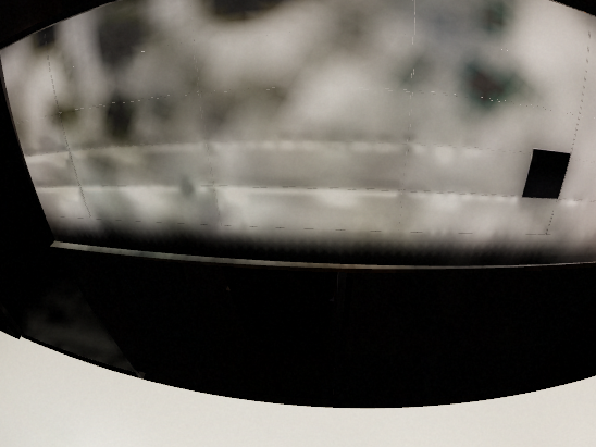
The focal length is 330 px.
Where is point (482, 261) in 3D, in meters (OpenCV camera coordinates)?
(0.461, 0.098, 0.726)

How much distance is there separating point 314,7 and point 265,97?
192 mm

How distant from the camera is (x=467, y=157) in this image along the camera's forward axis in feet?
1.946

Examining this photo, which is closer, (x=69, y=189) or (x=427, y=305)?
(x=69, y=189)

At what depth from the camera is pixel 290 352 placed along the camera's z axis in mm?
1385

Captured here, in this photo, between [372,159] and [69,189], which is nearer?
[372,159]

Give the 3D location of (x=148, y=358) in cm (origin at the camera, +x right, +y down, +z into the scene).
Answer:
(-70.5, 64.9, 135.5)

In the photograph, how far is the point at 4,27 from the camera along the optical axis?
0.522 m

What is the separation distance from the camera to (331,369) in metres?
1.324

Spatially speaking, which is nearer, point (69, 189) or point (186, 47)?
point (186, 47)

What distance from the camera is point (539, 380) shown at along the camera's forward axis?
1.112 meters

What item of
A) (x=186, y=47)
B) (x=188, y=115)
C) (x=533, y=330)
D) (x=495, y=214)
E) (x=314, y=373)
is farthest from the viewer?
(x=314, y=373)

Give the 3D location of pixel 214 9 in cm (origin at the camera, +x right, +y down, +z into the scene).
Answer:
(-15.0, -38.9, 49.2)

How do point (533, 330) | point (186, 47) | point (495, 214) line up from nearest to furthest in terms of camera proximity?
point (186, 47) < point (495, 214) < point (533, 330)

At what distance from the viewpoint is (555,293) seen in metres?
0.992

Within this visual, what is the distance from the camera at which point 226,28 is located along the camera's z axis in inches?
20.14

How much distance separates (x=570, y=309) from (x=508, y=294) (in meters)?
0.292

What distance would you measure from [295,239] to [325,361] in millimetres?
848

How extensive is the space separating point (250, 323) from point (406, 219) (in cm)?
82.7

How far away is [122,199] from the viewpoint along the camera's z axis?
0.744m

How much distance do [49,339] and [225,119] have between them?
1733 mm

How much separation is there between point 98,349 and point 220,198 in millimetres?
1208

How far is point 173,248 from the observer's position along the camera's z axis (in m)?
0.808
